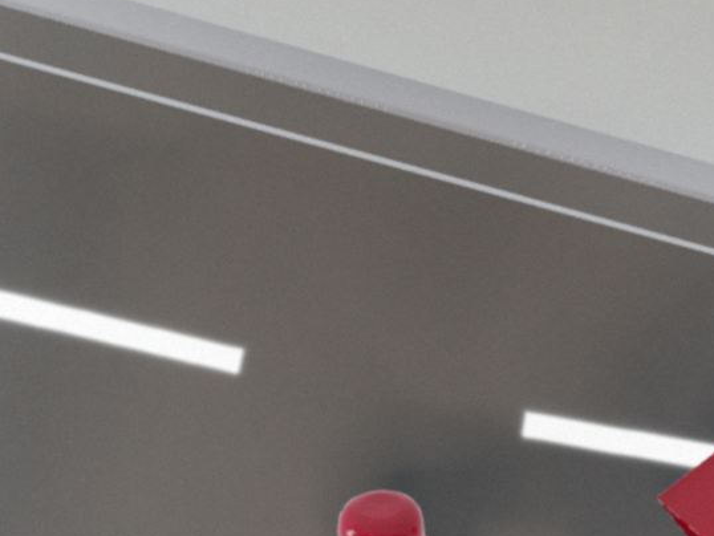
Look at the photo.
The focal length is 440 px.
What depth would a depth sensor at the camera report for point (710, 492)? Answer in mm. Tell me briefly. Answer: Maybe 127 mm.
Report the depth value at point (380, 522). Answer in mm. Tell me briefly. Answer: Roughly 124 mm.
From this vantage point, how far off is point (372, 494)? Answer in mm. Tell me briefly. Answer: It's about 140 mm away.
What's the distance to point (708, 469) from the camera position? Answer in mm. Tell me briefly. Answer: Maybe 135 mm.
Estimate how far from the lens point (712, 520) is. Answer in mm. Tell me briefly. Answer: Looks like 120 mm.
